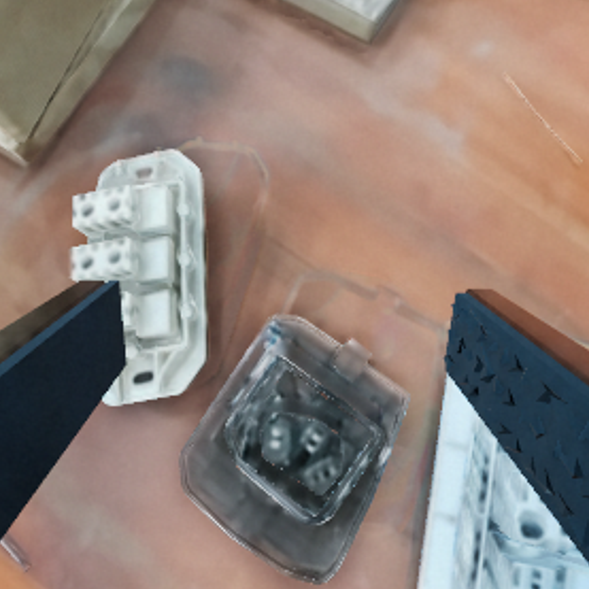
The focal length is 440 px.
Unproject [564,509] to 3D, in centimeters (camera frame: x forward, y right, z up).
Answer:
(5.9, 3.3, -2.7)

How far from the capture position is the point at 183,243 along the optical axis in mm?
170

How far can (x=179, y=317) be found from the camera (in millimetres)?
169

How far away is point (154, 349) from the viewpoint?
16.3 centimetres

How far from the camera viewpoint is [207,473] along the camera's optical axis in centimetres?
17.2

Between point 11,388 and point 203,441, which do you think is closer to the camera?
point 11,388

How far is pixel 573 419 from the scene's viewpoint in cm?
5.7

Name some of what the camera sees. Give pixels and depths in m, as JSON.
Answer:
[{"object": "smoky clear socket", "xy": [262, 443], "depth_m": 0.152}]

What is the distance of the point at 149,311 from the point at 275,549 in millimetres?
101

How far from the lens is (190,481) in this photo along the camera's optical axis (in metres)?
0.171

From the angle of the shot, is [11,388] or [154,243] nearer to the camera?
[11,388]

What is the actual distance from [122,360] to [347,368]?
0.337 ft

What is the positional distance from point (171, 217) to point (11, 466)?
129mm

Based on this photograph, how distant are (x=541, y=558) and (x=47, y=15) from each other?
10.21 inches

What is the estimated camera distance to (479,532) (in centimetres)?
16.2

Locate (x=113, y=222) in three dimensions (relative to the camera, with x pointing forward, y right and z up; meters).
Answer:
(0.160, -0.069, 0.027)

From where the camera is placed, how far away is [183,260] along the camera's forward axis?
167 mm
